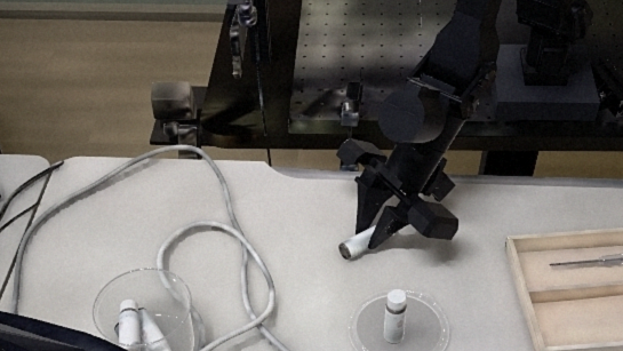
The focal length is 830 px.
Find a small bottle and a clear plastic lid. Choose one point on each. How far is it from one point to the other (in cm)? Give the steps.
Small bottle: pixel (354, 246), depth ≈ 107.3 cm
Clear plastic lid: pixel (367, 342), depth ≈ 99.4 cm
Offset across the image ≈ 11.8 cm
Depth offset = 107.3 - 99.4 = 7.9 cm
Distance = √(offset across the image² + depth offset²) = √(11.8² + 7.9²) = 14.2 cm
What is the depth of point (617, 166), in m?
2.218
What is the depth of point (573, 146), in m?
1.220
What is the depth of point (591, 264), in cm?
106.0
